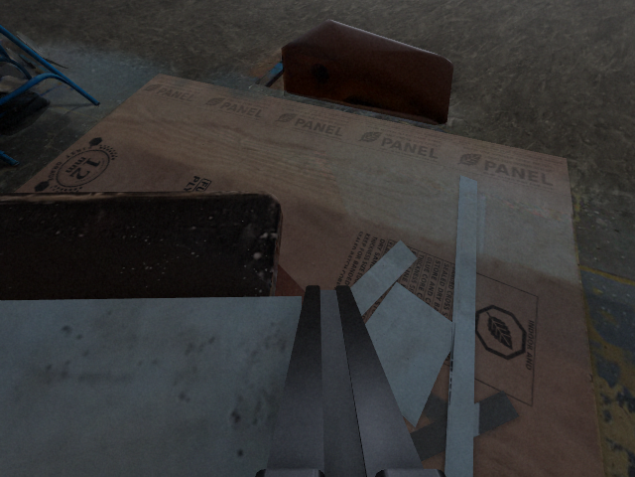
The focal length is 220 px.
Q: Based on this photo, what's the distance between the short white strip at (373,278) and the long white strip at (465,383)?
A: ~294 millimeters
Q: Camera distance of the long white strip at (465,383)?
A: ~485 millimeters
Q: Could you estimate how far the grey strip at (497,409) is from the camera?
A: ~463 millimeters
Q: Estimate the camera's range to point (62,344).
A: ~97 millimeters
